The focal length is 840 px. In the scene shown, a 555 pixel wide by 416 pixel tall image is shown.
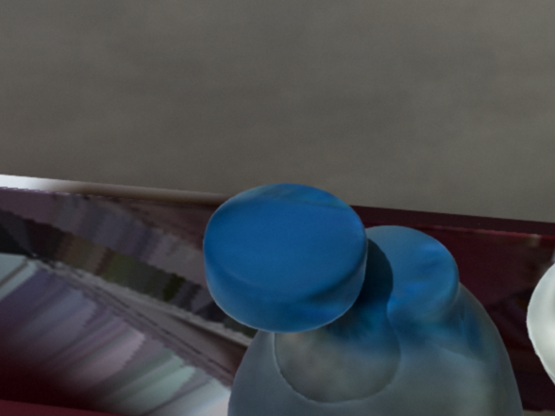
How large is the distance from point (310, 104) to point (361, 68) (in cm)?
2.1

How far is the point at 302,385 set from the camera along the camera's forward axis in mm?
195

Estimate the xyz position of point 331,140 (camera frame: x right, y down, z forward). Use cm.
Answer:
(1.7, -2.2, 26.8)

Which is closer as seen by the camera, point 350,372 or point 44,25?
point 350,372

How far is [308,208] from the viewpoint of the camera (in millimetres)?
185

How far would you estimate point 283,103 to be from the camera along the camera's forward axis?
26.1 centimetres

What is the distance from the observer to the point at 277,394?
7.90 inches

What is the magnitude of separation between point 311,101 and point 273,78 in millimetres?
14

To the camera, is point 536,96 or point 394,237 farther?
point 536,96

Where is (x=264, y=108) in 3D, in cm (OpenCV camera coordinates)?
(-0.4, -3.1, 26.3)

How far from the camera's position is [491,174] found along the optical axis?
0.269 metres

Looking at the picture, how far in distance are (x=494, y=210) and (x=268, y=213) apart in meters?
0.120

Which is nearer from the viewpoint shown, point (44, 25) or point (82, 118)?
point (44, 25)

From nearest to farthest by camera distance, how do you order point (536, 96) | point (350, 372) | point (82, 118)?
point (350, 372)
point (536, 96)
point (82, 118)

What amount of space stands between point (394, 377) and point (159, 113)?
0.411 ft

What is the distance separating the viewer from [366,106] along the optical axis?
0.844 feet

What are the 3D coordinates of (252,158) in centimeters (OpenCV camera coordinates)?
(-0.8, -1.6, 27.7)

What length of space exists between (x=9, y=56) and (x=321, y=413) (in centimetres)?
15.2

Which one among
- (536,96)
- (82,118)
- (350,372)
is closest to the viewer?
(350,372)

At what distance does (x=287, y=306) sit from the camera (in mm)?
169

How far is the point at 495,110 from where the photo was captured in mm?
253

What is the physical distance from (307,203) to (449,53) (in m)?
0.082

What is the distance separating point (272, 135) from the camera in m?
0.270
